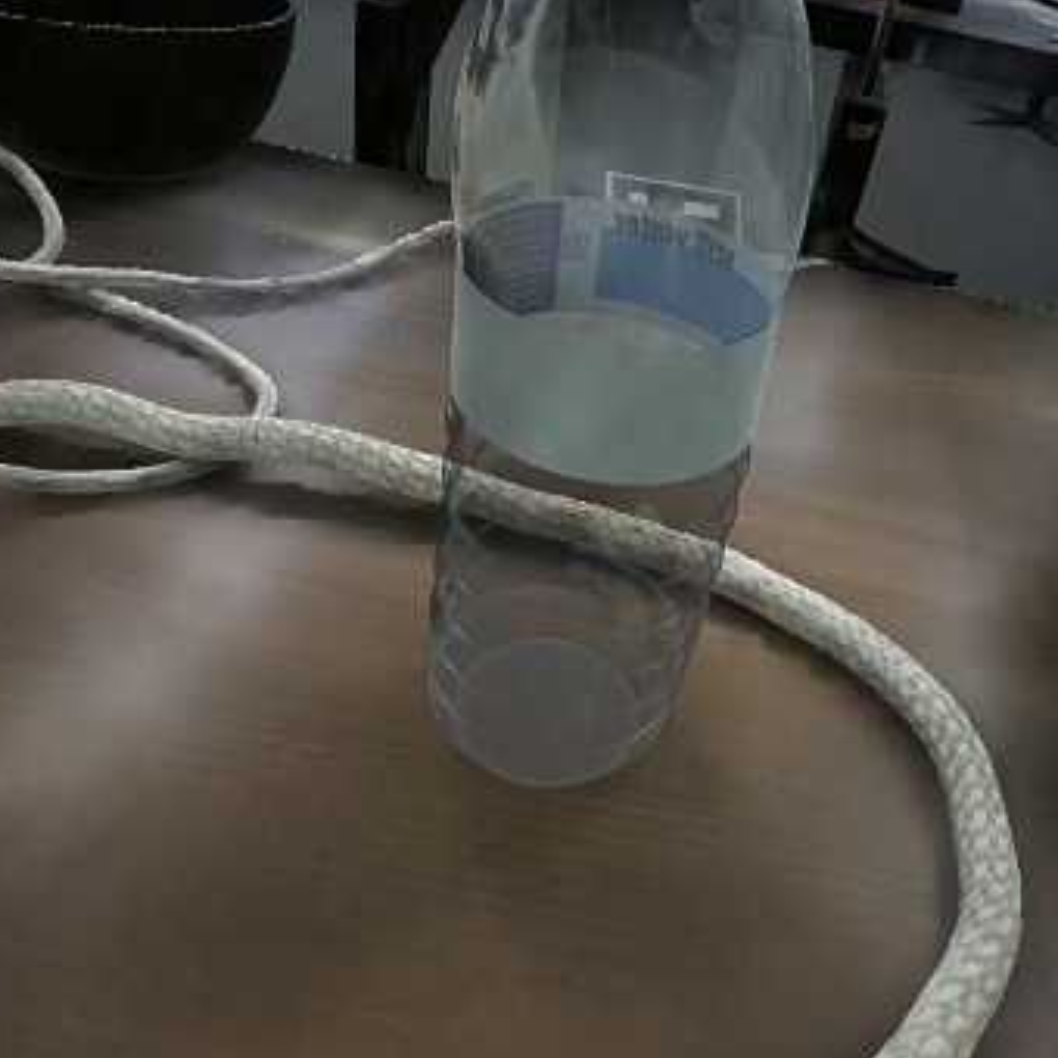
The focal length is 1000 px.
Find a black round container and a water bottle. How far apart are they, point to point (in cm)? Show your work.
Black round container: pixel (79, 20), depth ≈ 50.8 cm
Water bottle: pixel (564, 266), depth ≈ 14.8 cm
Difference across the image ≈ 35.4 cm
Depth difference = 50.8 − 14.8 = 36.0 cm
Distance = √(difference across the image² + depth difference²) = √(35.4² + 36.0²) = 50.5 cm
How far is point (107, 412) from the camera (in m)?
0.295
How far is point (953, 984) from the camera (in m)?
0.201
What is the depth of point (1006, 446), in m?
0.401
